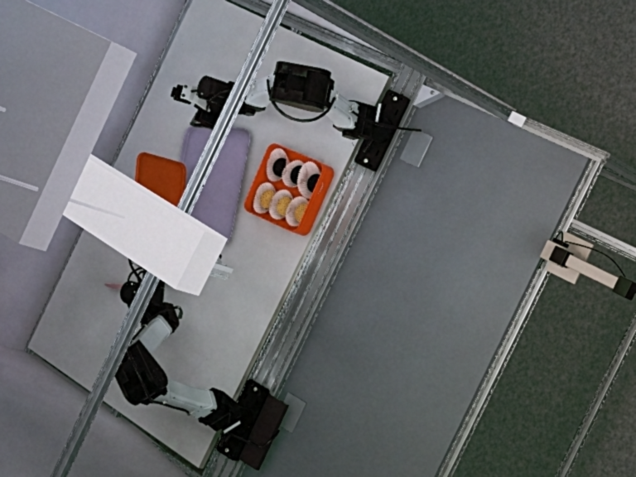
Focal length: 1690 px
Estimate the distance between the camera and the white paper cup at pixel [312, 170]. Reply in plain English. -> The white paper cup at pixel [312, 170] has a depth from the camera of 4.25 m.
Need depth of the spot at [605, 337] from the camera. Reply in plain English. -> The range from the camera to the spot at [605, 337] is 4.57 m.
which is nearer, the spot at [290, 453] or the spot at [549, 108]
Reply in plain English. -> Of the spot at [290, 453] and the spot at [549, 108], the camera is closer to the spot at [290, 453].
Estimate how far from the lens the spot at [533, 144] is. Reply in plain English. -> The spot at [533, 144] sits 3.96 m from the camera.
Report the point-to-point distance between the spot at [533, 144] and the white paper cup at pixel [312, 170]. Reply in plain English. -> The distance of the spot at [533, 144] from the white paper cup at pixel [312, 170] is about 0.60 m.
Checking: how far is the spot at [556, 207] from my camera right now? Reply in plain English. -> From the viewpoint of this photo, the spot at [556, 207] is 3.90 m away.
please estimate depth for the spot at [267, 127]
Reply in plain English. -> The camera is separated from the spot at [267, 127] by 4.38 m.
